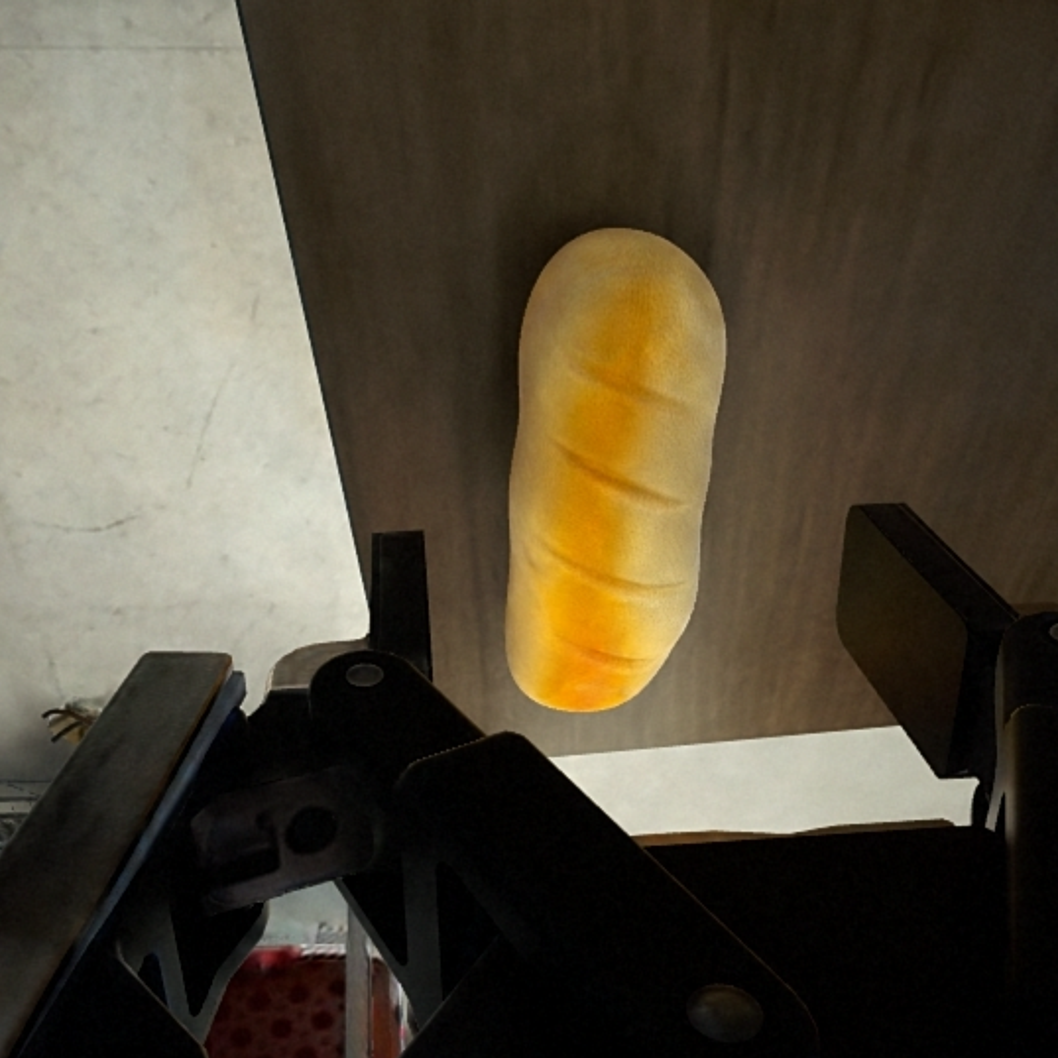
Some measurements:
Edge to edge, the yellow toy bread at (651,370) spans 3 centimetres.
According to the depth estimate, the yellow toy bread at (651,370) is 16 centimetres from the camera.
